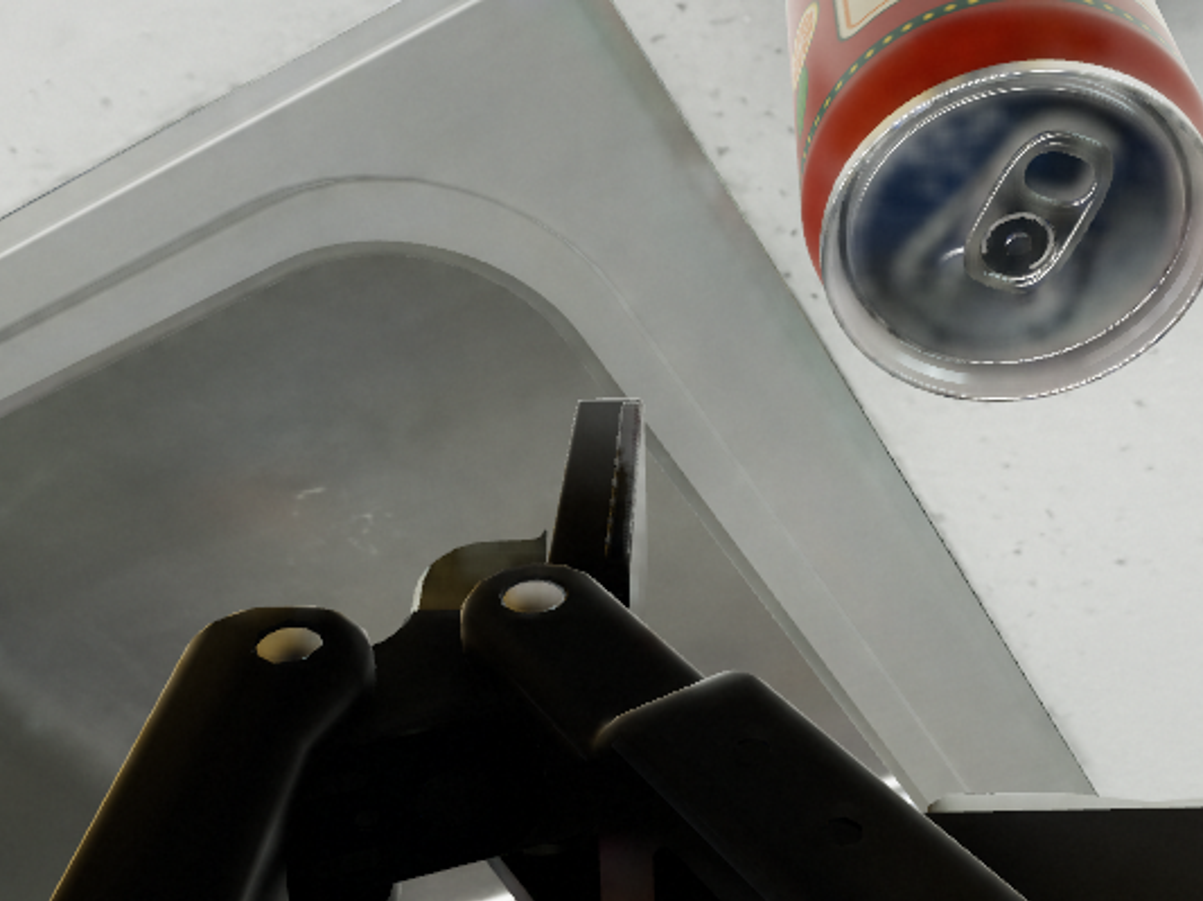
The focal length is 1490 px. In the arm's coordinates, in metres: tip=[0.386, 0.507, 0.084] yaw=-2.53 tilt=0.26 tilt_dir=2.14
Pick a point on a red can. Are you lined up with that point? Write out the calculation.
Red can: at (1010, 141)
Spot straight below the gripper: (931, 242)
Offset right in the picture: about 0.009 m
Offset up in the picture: about 0.016 m
Picture right, in the arm's axes = (cos(yaw), sin(yaw)) = (cos(-2.53), sin(-2.53)) = (-0.819, -0.574)
Picture up, in the arm's axes = (-sin(yaw), cos(yaw)) = (0.574, -0.819)
Move = offset right * picture right + offset up * picture up = 0.009 * (-0.819, -0.574) + 0.016 * (0.574, -0.819) = (0.002, -0.018) m
New position = tip + move = (0.386, 0.507) + (0.002, -0.018) = (0.388, 0.489) m
Length of the move = sqrt(0.002^2 + (-0.018)^2) = 0.018 m
Lined up (within 0.02 m)? 0.018 < 0.02, so yes
